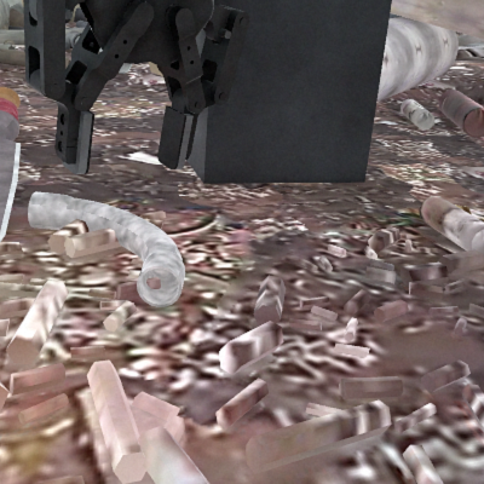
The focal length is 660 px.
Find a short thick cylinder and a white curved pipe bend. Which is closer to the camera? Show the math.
Short thick cylinder: pixel (445, 212), depth ≈ 44.9 cm
White curved pipe bend: pixel (151, 248), depth ≈ 35.0 cm
Comparison: 35.0 < 44.9
Closer: white curved pipe bend
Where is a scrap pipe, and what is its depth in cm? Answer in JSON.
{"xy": [421, 120], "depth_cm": 85.5}
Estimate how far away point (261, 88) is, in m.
0.506
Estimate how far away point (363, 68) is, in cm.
52.3
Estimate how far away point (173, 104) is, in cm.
42.6
